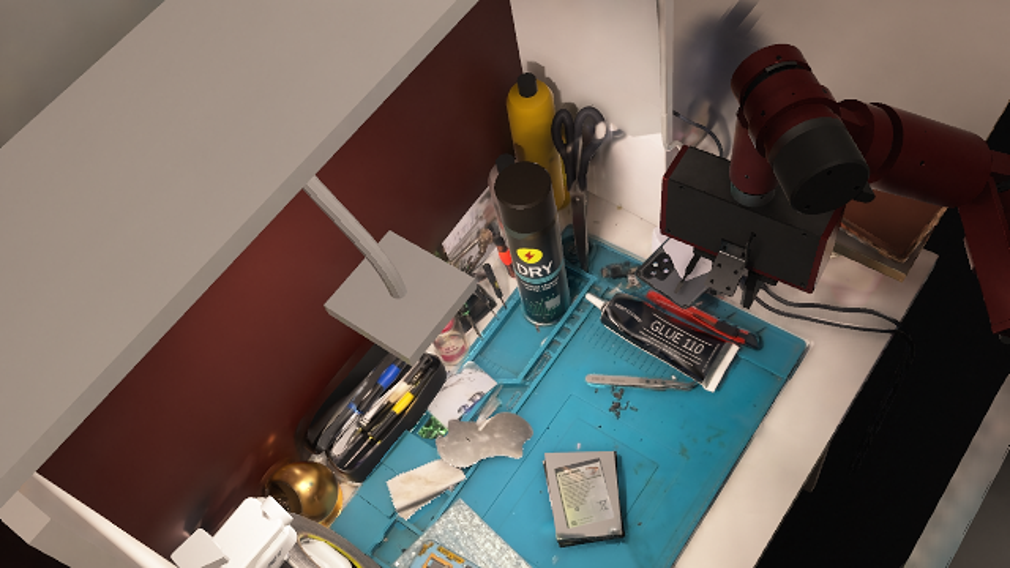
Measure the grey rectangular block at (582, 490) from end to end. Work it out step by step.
Actual size ≈ 8.6 cm
Edges: (579, 451), (587, 537)
Size in the image = sqrt((587 - 579)^2 + (537 - 451)^2) = 86 px
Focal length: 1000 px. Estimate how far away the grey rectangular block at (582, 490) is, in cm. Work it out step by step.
Depth = focal length * actual size / size in the image = 1000 * 8.6 / 86 = 100.0 cm
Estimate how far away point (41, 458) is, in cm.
51.1
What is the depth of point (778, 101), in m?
0.703
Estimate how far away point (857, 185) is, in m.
0.695
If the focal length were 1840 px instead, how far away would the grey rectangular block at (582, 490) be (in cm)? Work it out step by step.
Depth = focal length * actual size / size in the image = 1840 * 8.6 / 86 = 184.0 cm
